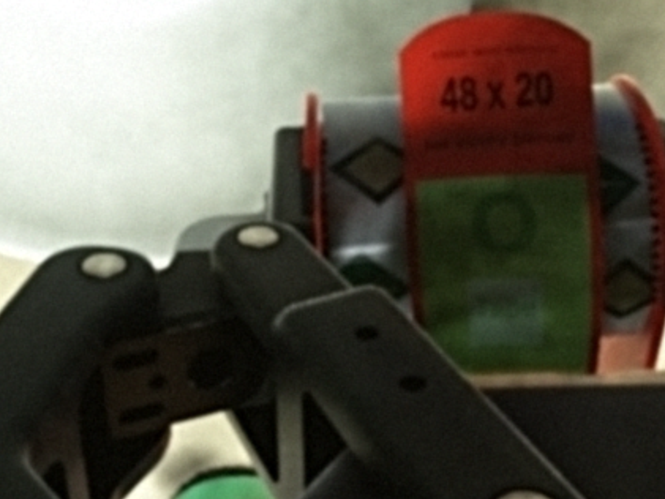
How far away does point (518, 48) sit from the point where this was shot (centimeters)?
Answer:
approx. 13.0 centimeters
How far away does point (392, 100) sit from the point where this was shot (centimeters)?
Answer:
approx. 16.0 centimeters
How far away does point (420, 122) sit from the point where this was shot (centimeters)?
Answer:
approx. 13.0 centimeters
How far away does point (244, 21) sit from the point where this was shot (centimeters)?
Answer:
approx. 22.3 centimeters
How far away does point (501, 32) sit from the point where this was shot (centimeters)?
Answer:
approx. 13.0 centimeters
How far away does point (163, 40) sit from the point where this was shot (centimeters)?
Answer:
approx. 22.5 centimeters
